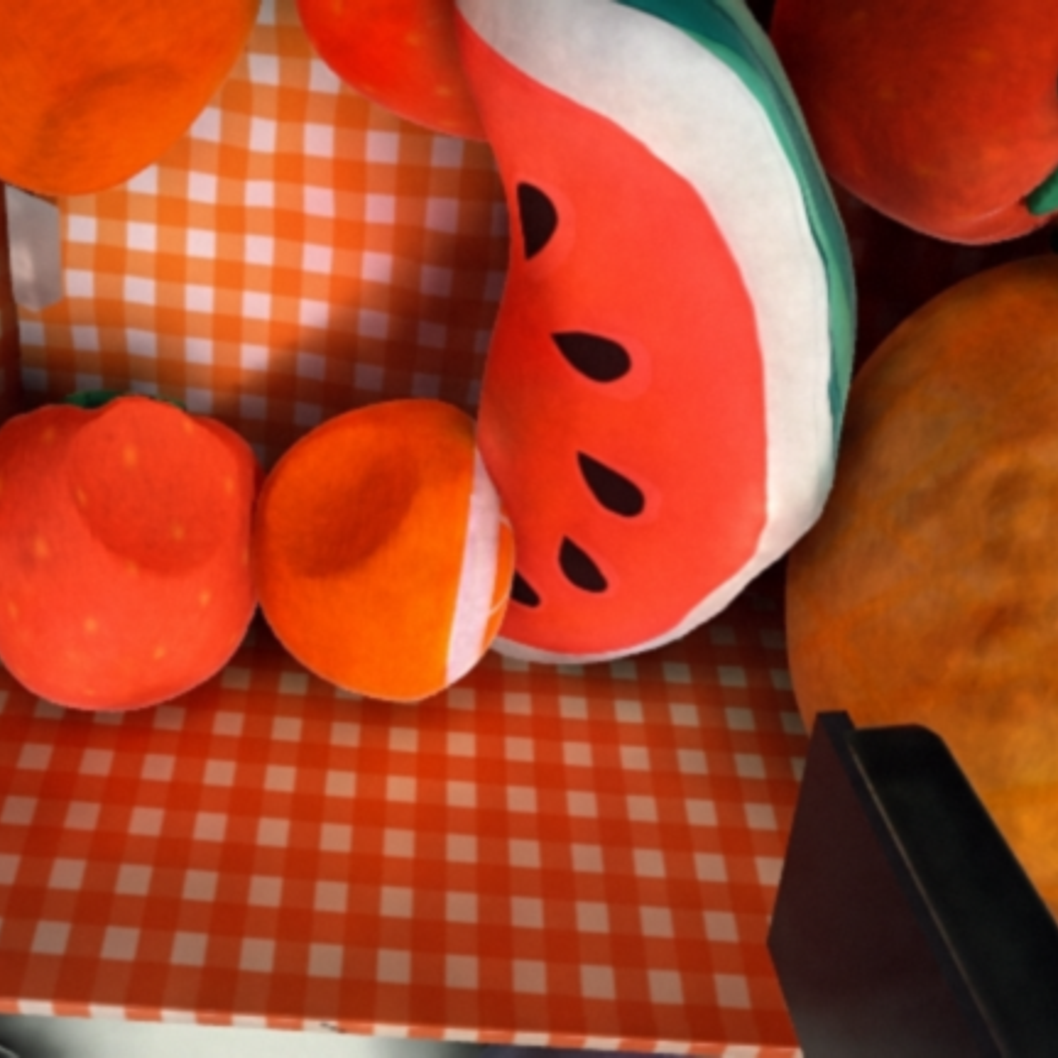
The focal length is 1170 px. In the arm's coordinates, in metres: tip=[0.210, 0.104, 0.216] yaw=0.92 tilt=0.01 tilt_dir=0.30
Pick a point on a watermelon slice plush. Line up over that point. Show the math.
Watermelon slice plush: pixel (728, 292)
Spot straight below the gripper: (389, 219)
Gap right in the image ≈ 0.044 m
Gap up in the image ≈ 0.008 m (measured in the arm's xy plane; from this camera angle, the point appears below the landing spot)
Image right, in the arm's axes = (cos(yaw), sin(yaw)) = (cos(0.92), sin(0.92)) = (0.606, 0.796)
Image up, in the arm's axes = (-sin(yaw), cos(yaw)) = (-0.796, 0.606)
Move = gap right × image right + gap up × image up = 0.044 × (0.606, 0.796) + 0.008 × (-0.796, 0.606) = (0.020, 0.040) m
New position = tip + move = (0.210, 0.104) + (0.020, 0.040) = (0.230, 0.144) m
Distance to move = √(0.020² + 0.040²) = 0.045 m
Lined up already (within 0.02 m)? 0.045 ≥ 0.02, so no
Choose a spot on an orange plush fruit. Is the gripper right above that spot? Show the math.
Orange plush fruit: pixel (353, 527)
Spot straight below the gripper: (389, 219)
Gap right in the image ≈ -0.006 m
Gap up in the image ≈ -0.038 m
Image right, in the arm's axes = (cos(yaw), sin(yaw)) = (cos(0.92), sin(0.92)) = (0.606, 0.796)
Image up, in the arm's axes = (-sin(yaw), cos(yaw)) = (-0.796, 0.606)
Move = gap right × image right + gap up × image up = -0.006 × (0.606, 0.796) + (-0.038) × (-0.796, 0.606) = (0.027, -0.028) m
New position = tip + move = (0.210, 0.104) + (0.027, -0.028) = (0.237, 0.076) m
Distance to move = √(0.027² + (-0.028)²) = 0.039 m
Lined up (within 0.02 m)? 0.039 ≥ 0.02, so no
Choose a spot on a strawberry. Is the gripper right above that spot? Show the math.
Strawberry: pixel (111, 589)
Spot straight below the gripper: (389, 219)
Gap right in the image ≈ -0.043 m
Gap up in the image ≈ -0.044 m
Image right, in the arm's axes = (cos(yaw), sin(yaw)) = (cos(0.92), sin(0.92)) = (0.606, 0.796)
Image up, in the arm's axes = (-sin(yaw), cos(yaw)) = (-0.796, 0.606)
Move = gap right × image right + gap up × image up = -0.043 × (0.606, 0.796) + (-0.044) × (-0.796, 0.606) = (0.009, -0.061) m
New position = tip + move = (0.210, 0.104) + (0.009, -0.061) = (0.219, 0.043) m
Distance to move = √(0.009² + (-0.061)²) = 0.062 m
Lined up (within 0.02 m)? 0.062 ≥ 0.02, so no
